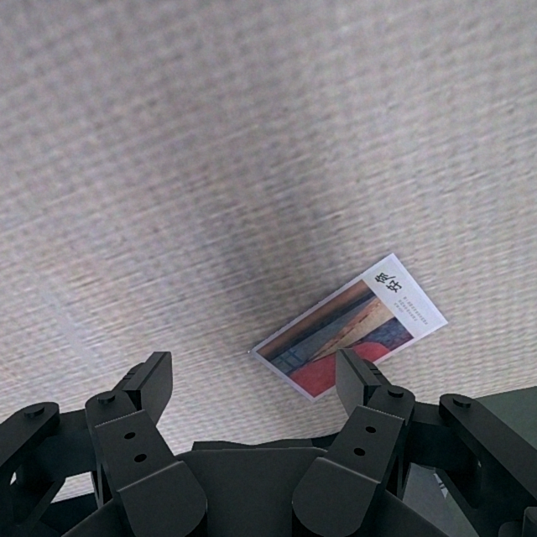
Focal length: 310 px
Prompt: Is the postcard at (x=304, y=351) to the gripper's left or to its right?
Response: right

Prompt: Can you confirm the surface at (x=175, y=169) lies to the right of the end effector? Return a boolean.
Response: false

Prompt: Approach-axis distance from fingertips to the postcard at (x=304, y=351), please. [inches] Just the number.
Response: 4.3

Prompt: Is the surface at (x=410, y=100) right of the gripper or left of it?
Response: right

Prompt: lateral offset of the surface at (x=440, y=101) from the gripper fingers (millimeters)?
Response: right 105

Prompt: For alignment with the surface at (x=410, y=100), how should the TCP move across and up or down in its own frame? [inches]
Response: right 3.4; up 5.4

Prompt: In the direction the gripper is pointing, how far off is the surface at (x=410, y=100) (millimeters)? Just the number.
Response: 40

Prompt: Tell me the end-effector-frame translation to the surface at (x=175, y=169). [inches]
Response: left 1.9; up 4.0; forward 2.1

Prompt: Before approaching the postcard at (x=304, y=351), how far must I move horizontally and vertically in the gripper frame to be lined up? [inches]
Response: right 1.6; down 1.5

